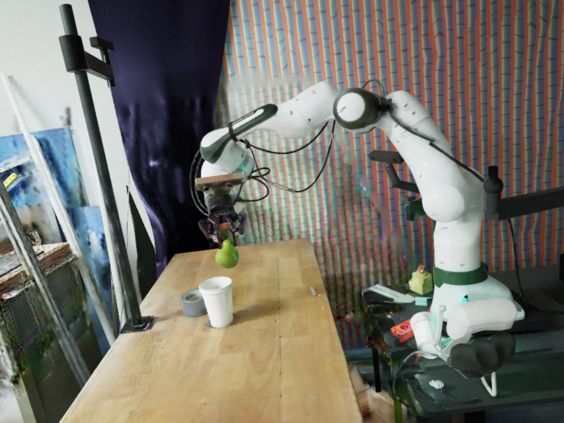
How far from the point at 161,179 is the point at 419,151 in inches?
48.86

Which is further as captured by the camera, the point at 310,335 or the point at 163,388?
the point at 310,335

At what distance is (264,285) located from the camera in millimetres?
1303

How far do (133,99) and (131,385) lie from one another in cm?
129.9

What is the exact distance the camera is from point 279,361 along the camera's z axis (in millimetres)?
899

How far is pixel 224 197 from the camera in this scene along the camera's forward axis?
1135 mm

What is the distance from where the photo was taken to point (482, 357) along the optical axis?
2.606ft

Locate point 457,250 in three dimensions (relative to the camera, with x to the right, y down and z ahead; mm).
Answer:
(435, 98, 1004)

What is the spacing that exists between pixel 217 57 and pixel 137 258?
1053mm

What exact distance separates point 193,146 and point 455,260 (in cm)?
125.2

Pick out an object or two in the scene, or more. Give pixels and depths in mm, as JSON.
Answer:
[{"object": "white arrow-shaped bracket", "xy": [402, 299], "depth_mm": 1286}, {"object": "green avocado", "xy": [225, 259], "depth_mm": 1061}, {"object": "orange spirit level", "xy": [401, 329], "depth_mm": 1078}, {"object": "white cup", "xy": [218, 307], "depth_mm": 1053}, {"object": "emergency stop button", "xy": [419, 285], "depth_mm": 1298}]

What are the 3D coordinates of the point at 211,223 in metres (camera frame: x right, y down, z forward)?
(-0.197, 0.032, 1.105)

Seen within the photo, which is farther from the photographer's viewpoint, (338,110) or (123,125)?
(123,125)

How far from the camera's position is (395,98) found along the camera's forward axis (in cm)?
100.4

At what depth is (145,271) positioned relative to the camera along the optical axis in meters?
2.068

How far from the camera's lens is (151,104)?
1.775 meters

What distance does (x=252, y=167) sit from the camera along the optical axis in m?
1.208

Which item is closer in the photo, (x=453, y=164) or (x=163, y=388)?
(x=163, y=388)
